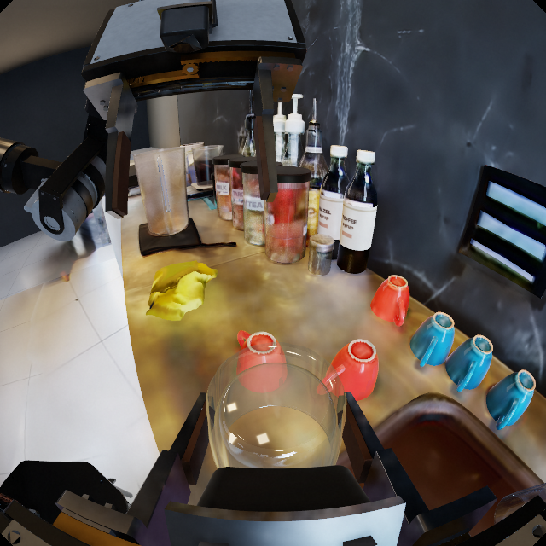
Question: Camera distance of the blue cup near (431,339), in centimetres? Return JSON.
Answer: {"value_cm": 29.4}

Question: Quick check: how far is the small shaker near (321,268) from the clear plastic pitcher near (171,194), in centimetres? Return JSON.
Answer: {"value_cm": 39.9}

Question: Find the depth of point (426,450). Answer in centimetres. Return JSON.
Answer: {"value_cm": 19.9}

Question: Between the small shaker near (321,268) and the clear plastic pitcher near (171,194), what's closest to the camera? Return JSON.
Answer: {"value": "small shaker"}

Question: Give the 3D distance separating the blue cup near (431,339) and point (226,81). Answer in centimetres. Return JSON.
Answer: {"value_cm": 35.9}

